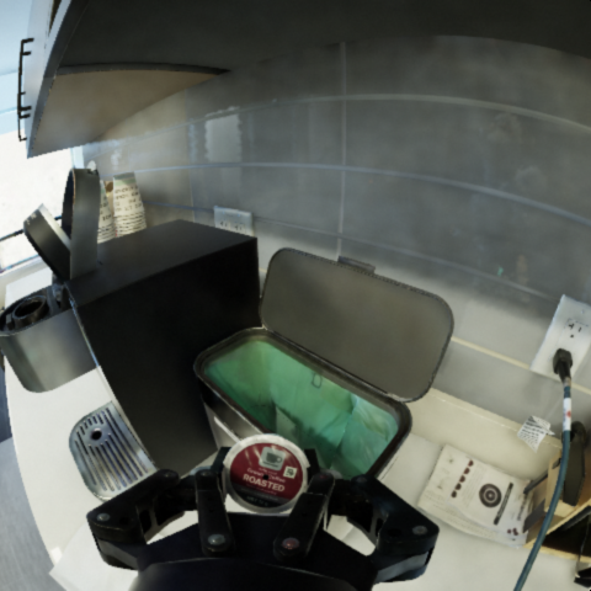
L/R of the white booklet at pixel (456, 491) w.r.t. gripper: right
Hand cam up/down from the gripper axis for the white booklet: down
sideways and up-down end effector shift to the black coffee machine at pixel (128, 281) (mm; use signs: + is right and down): [-140, -129]
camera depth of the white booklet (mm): 325
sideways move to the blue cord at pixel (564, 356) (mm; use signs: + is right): +351
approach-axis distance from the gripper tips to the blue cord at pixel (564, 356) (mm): 58
